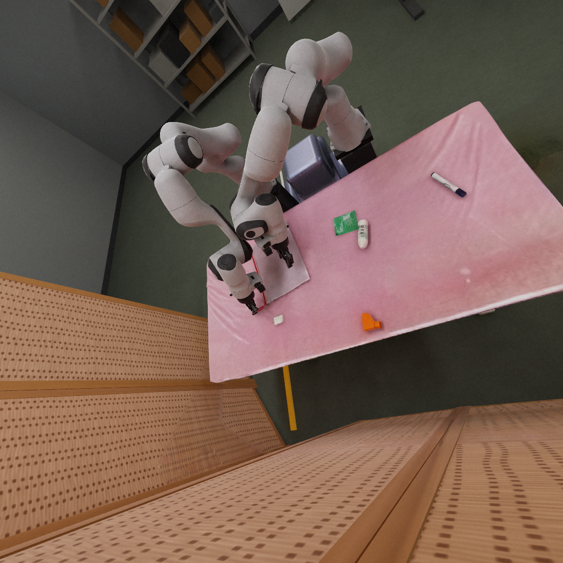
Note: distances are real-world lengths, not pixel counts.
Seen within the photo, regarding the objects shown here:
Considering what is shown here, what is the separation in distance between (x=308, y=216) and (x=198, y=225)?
515 millimetres

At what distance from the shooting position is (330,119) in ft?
3.42

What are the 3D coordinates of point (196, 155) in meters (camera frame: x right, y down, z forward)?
(-0.274, -0.405, 0.852)

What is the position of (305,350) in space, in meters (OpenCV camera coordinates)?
(0.094, 0.266, 1.019)

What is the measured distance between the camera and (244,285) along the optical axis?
991 millimetres

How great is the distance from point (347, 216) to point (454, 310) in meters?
0.52

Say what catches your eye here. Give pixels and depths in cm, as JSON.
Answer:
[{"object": "green flat packet", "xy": [348, 219], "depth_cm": 107.9}]

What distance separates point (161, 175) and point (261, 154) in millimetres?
337

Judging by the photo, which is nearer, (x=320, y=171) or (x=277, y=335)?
(x=277, y=335)

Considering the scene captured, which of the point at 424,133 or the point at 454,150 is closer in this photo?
the point at 454,150

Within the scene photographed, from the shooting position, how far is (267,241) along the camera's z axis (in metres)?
0.96

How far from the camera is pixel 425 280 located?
852mm

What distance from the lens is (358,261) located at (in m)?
1.00

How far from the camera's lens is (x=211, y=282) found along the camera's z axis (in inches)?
57.68

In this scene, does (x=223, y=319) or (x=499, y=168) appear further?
(x=223, y=319)

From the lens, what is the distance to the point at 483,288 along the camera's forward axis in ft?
2.49

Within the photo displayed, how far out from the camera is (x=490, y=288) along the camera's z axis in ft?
2.46

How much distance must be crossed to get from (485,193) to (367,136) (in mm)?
530
